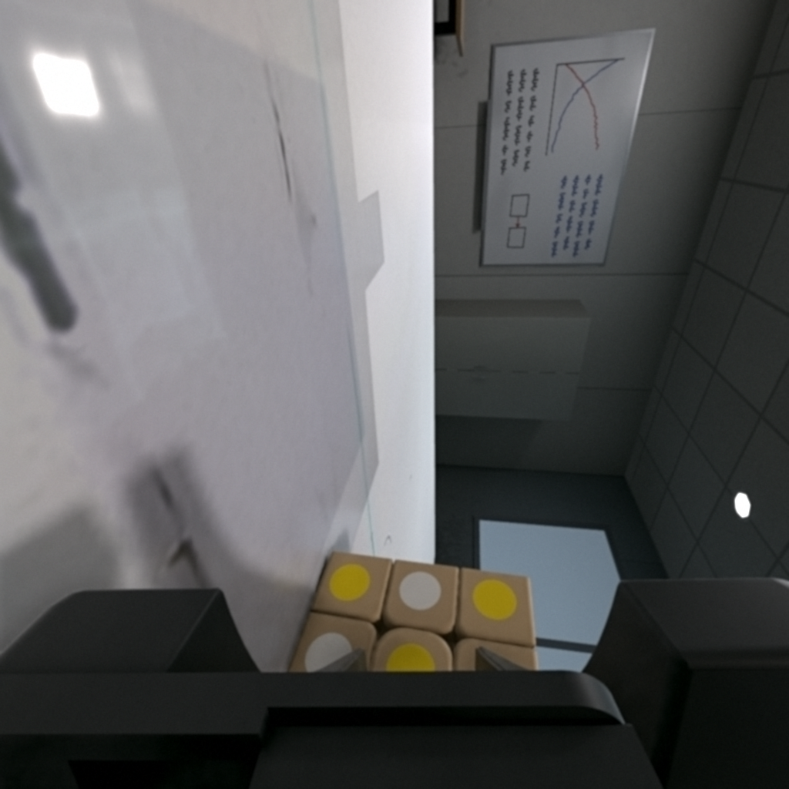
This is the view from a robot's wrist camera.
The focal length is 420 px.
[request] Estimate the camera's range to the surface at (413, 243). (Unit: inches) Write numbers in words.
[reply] Eighteen inches
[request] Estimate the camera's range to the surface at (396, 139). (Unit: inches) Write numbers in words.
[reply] Thirteen inches
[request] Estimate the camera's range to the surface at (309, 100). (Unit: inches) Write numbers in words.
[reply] Six inches
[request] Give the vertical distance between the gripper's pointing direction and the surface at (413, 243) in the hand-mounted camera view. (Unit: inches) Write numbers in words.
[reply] Six inches up
